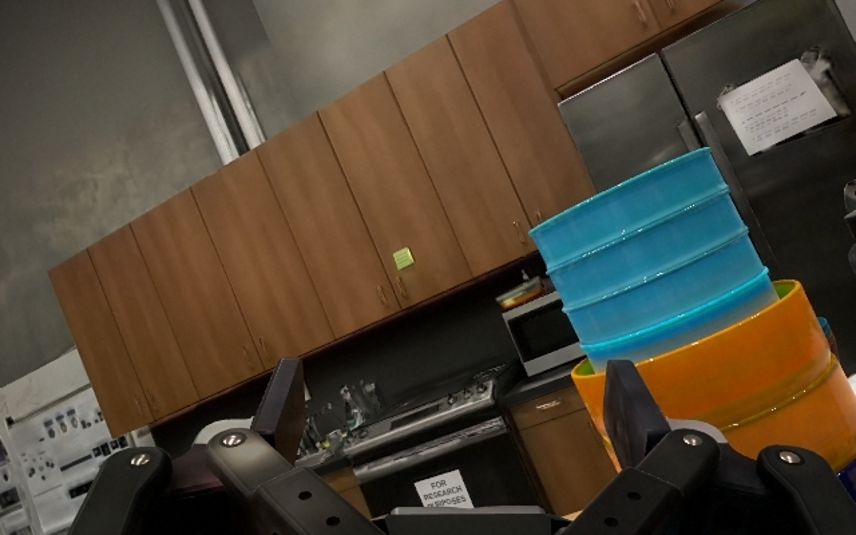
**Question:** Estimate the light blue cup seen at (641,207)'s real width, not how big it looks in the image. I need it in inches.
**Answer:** About 0.6 inches.

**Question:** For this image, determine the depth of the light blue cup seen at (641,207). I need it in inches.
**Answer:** 9.2 inches, roughly.

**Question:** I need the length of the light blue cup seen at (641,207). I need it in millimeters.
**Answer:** Approximately 68 millimeters.

